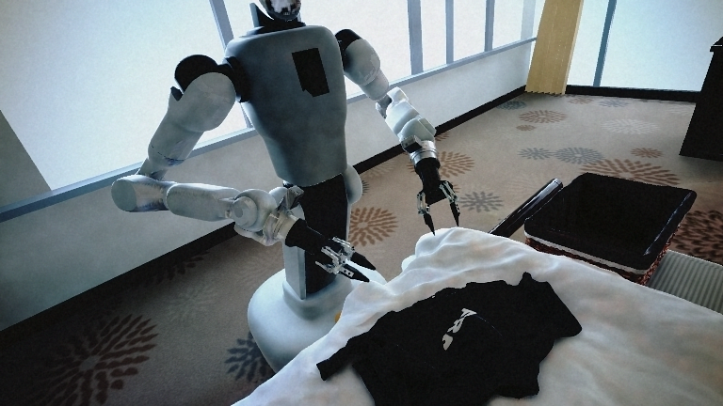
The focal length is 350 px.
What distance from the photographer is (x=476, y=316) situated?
0.730 metres

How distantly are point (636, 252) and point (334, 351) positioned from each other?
3.407ft

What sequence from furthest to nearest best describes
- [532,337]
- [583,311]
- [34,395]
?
[34,395]
[583,311]
[532,337]

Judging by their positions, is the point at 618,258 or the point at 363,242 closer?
the point at 618,258

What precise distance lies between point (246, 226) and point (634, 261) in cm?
91.1

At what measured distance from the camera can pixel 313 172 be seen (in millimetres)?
905

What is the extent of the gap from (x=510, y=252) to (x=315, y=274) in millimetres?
621

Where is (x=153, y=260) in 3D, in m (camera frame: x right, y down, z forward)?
(-1.258, 0.351, 2.102)

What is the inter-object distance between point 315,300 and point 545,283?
79.3cm

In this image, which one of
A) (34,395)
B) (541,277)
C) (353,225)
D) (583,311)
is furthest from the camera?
(353,225)

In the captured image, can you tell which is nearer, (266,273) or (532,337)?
(532,337)

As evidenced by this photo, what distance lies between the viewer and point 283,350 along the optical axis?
1224 mm

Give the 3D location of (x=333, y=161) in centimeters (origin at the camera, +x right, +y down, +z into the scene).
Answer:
(-7.5, -11.2, 93.1)

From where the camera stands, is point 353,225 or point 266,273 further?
point 353,225

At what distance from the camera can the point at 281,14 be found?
76.3 centimetres

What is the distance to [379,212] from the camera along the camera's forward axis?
243.1 cm

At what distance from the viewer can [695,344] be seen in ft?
2.139

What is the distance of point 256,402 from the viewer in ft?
2.358

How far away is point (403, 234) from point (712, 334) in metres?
1.566

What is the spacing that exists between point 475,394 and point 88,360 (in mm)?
1826

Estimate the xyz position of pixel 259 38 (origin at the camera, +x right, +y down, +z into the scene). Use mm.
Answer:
(-222, -359, 753)

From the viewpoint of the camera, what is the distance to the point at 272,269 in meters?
2.034

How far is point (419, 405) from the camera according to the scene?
632 mm
